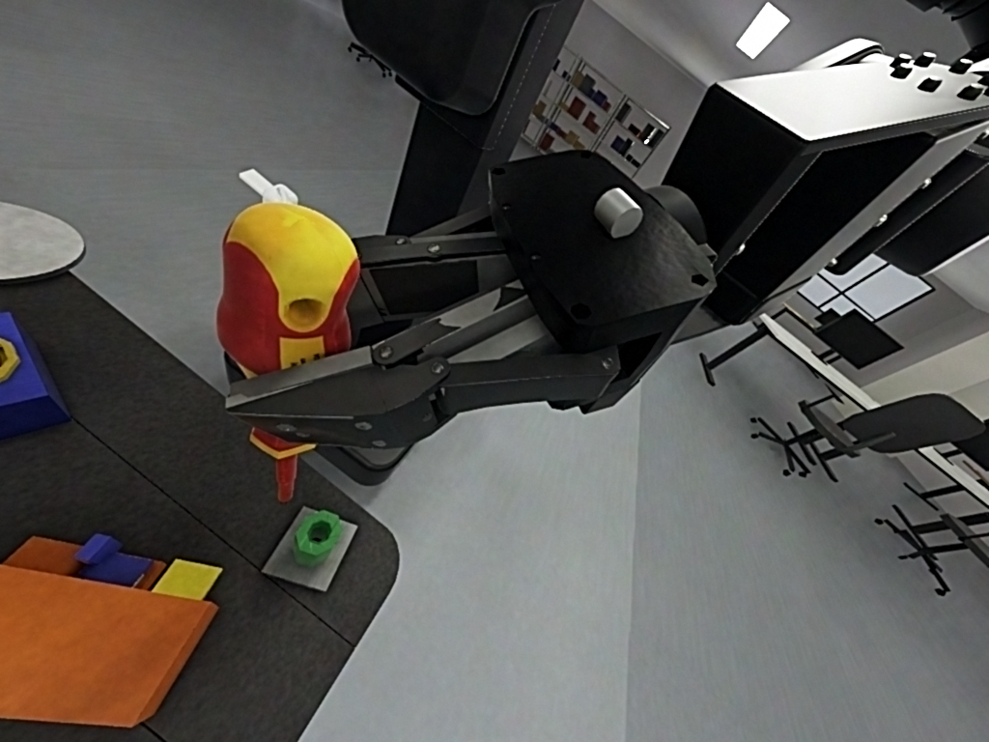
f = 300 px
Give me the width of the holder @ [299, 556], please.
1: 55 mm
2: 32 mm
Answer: 1
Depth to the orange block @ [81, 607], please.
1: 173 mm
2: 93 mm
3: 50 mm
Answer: 1
